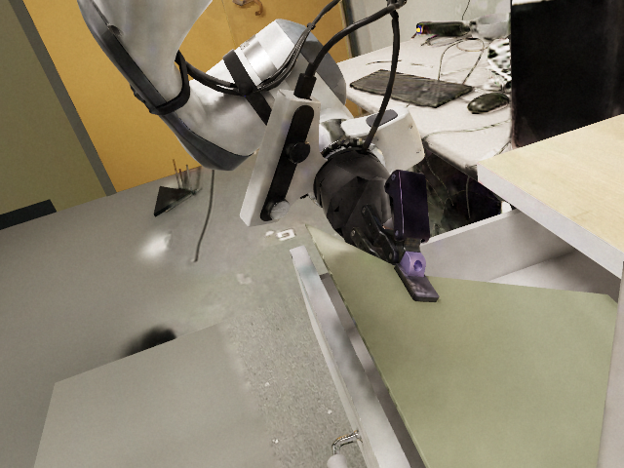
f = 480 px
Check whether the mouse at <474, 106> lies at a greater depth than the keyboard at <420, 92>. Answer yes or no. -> no
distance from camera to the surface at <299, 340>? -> 5.6 ft
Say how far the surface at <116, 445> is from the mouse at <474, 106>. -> 4.6 ft
